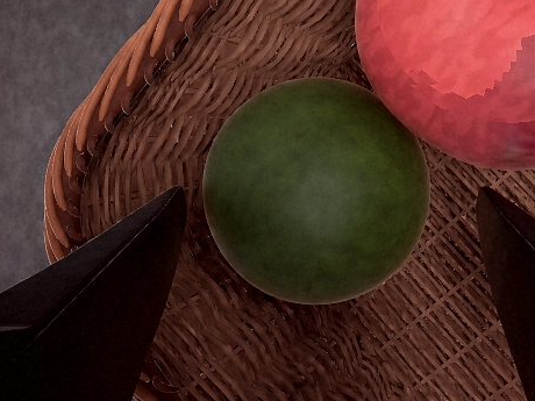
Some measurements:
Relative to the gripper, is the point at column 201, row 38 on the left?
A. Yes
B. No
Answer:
A
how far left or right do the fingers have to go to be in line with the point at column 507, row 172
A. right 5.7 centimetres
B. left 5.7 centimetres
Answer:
A
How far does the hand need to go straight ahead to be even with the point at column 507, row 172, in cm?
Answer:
2.5 centimetres
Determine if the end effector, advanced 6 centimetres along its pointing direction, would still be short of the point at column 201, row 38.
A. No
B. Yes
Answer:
A
